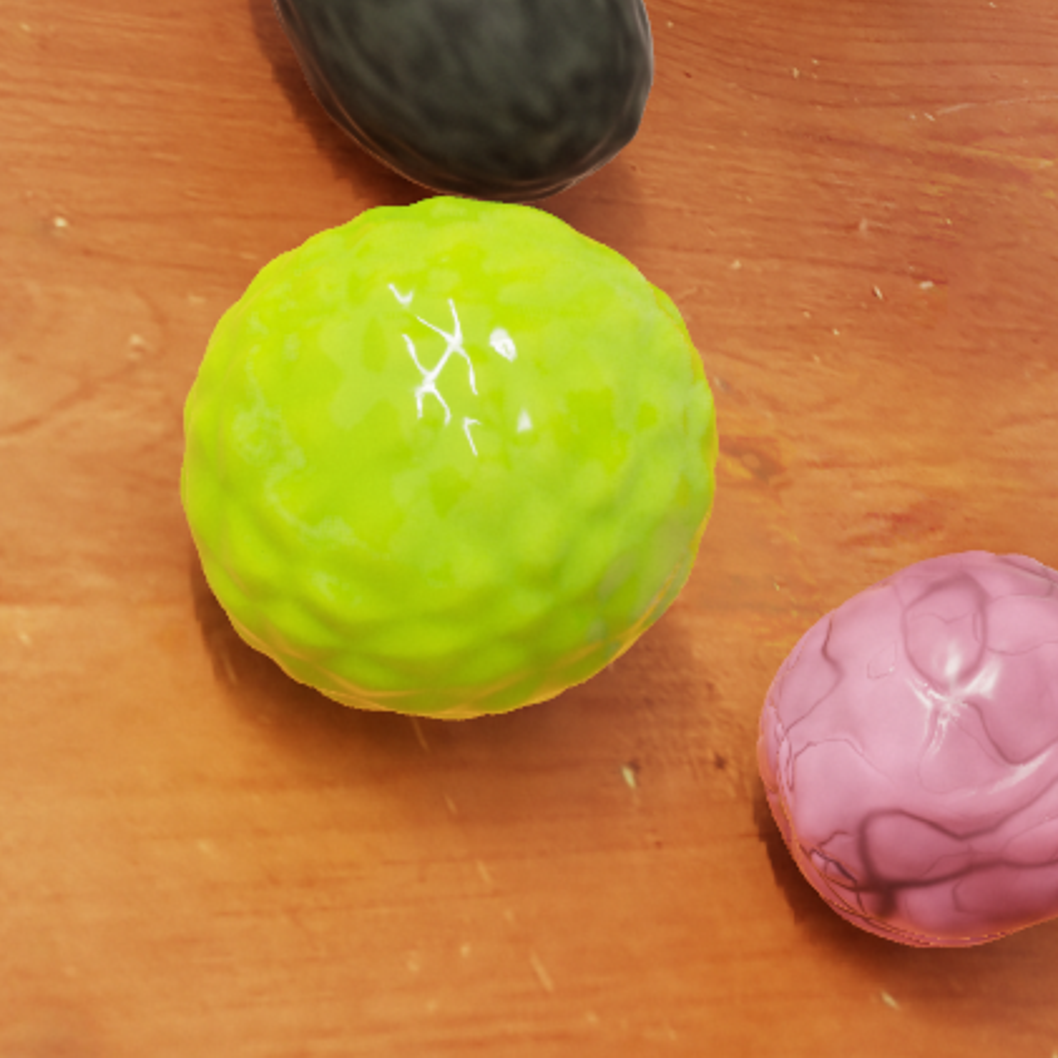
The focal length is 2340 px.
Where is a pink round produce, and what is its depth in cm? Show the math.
Position in the image: (926, 689)
Endpoints: (931, 947), (1025, 555)
Size in the image = √((1025 − 931)² + (947 − 555)²) = 403 px
Physical size ≈ 5.6 cm
Depth = focal length × physical size ÷ size in the image = 2340 × 5.6 ÷ 403 = 32.5 cm
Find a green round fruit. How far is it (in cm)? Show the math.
Position in the image: (473, 400)
Endpoints: (183, 424), (713, 491)
Size in the image = √((713 − 183)² + (491 − 424)²) = 534 px
Physical size ≈ 6.9 cm
Depth = focal length × physical size ÷ size in the image = 2340 × 6.9 ÷ 534 = 30.2 cm
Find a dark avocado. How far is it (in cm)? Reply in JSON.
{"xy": [468, 84], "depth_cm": 37.6}
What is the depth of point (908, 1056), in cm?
33.3
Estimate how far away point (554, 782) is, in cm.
33.7
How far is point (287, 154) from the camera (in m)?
0.404
